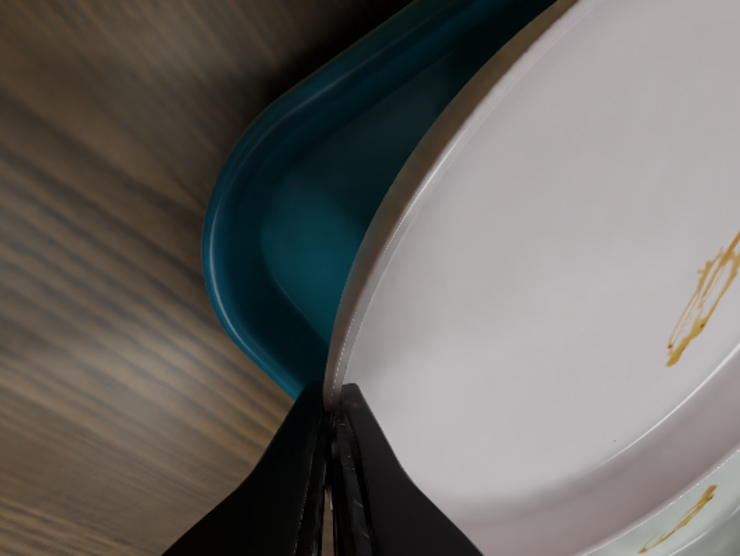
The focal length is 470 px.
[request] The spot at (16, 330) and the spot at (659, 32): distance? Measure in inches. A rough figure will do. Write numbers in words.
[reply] Seven inches
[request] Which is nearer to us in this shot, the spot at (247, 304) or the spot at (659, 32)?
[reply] The spot at (659, 32)
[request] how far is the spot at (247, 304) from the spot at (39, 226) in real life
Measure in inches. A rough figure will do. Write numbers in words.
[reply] Two inches
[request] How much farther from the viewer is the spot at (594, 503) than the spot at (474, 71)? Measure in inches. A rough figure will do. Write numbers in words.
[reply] Two inches
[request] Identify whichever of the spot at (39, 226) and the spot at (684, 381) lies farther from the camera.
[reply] The spot at (684, 381)
